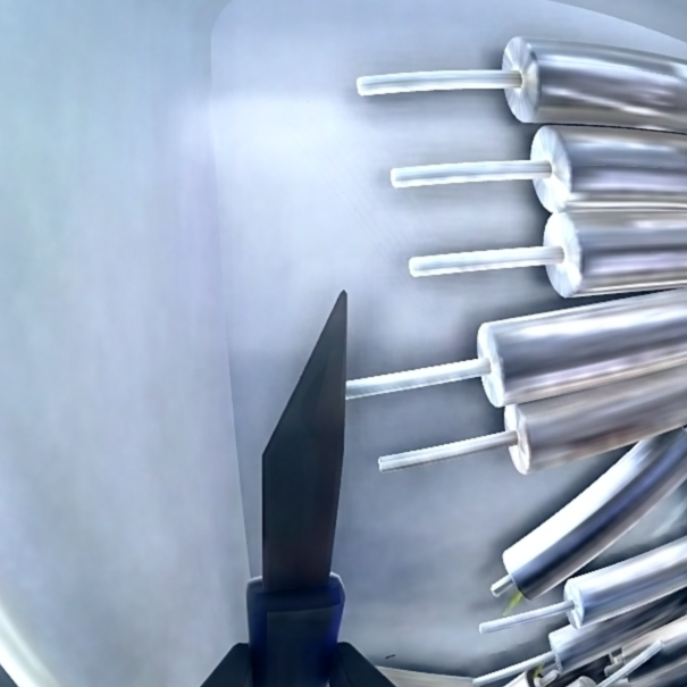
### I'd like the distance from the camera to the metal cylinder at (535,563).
Close to 8.4 centimeters.

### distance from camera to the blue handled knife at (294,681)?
The depth is 6.7 centimeters.

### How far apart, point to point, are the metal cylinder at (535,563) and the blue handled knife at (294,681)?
Estimated: 5.6 centimeters.

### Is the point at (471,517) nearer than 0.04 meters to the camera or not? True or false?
False

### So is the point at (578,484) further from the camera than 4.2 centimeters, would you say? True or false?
True

